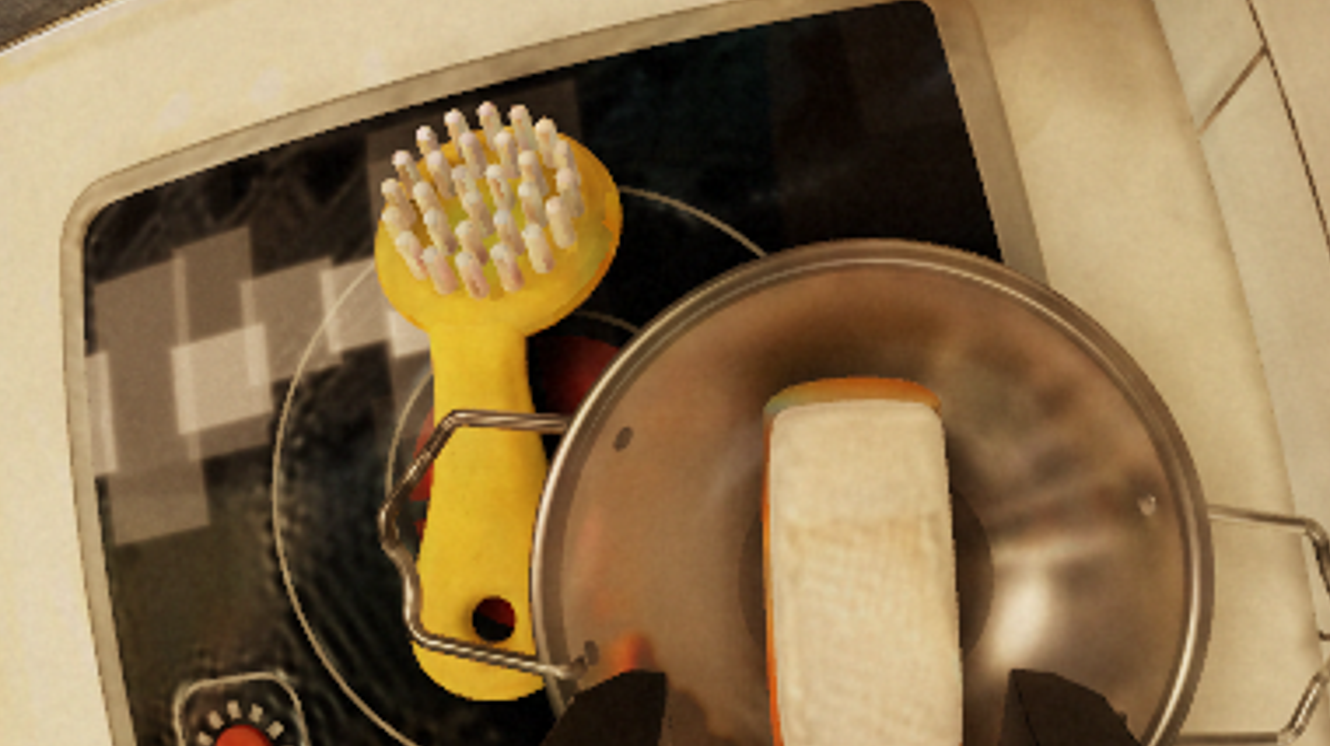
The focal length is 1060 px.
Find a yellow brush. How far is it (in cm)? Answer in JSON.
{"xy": [526, 260], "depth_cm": 16.4}
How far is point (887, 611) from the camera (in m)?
0.145
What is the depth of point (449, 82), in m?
0.185
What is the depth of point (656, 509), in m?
0.166
